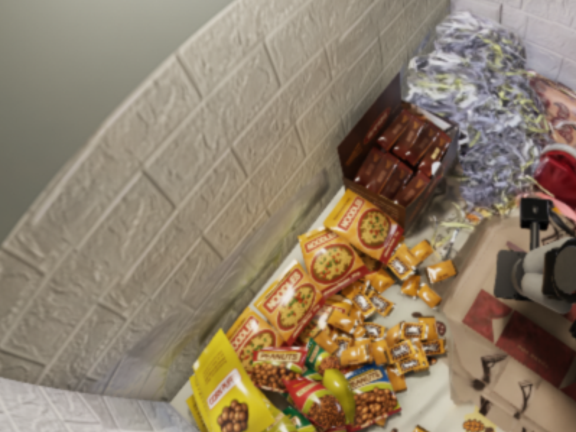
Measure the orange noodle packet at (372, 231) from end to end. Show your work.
Physical size ≈ 12.5 cm
Edges: (334, 206), (395, 246)
Size in pixels = sqrt((395 - 334)^2 + (246 - 206)^2) = 73 px
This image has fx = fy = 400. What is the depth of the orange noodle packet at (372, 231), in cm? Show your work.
Depth = focal length * physical size / size in pixels = 400 * 12.5 / 73 = 68.5 cm
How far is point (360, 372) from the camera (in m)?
0.61
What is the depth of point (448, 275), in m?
0.64
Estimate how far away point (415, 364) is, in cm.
58.2
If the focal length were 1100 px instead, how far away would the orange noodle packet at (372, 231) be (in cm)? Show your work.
Depth = focal length * physical size / size in pixels = 1100 * 12.5 / 73 = 188.4 cm
